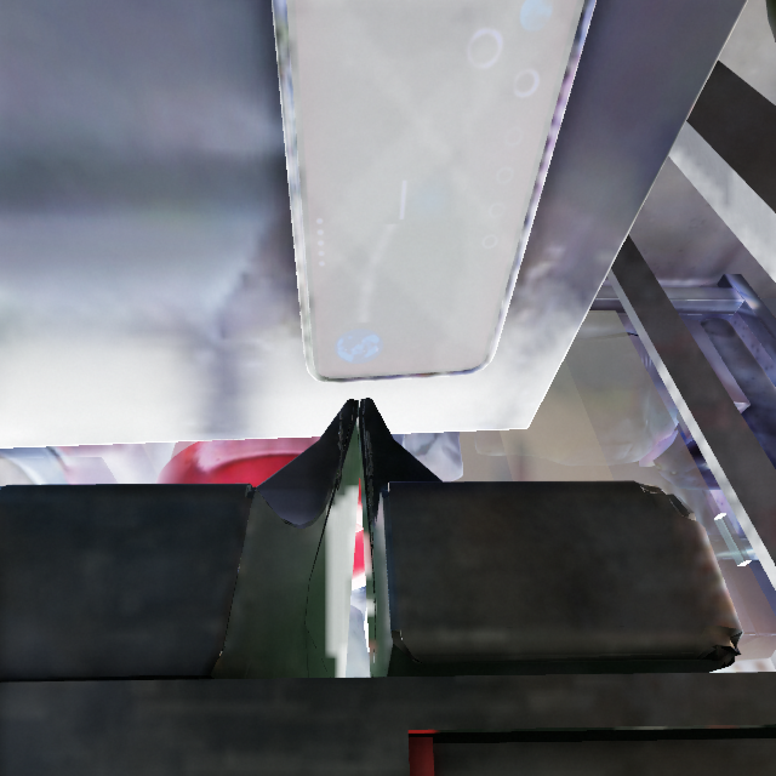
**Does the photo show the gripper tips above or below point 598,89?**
The gripper tips appear below point 598,89 in the photo.

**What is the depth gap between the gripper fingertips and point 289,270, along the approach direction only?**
The axial distance from the jaws to point 289,270 is 6.5 centimeters.

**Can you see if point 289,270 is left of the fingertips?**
yes

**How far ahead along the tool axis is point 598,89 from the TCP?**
The remaining forward travel before the fingers are even with point 598,89 is 8.0 centimeters.

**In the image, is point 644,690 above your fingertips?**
No.

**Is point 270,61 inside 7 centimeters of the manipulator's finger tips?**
no

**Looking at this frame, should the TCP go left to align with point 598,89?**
no

